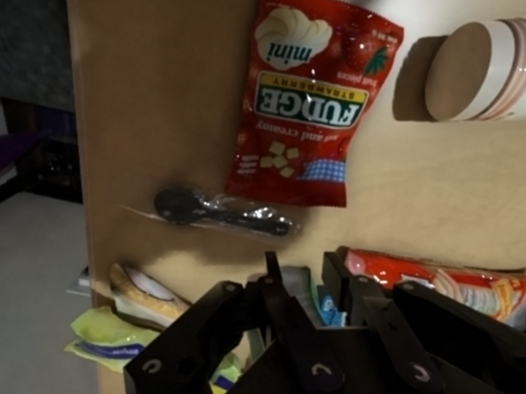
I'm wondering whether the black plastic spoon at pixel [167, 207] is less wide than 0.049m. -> Yes.
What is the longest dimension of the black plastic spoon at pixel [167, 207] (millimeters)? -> 193mm.
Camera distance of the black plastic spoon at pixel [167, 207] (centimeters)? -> 22.9cm.
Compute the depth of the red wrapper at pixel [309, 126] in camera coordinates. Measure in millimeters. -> 179mm.
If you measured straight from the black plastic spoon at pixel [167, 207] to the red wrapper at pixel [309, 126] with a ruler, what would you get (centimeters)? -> 14.1cm.
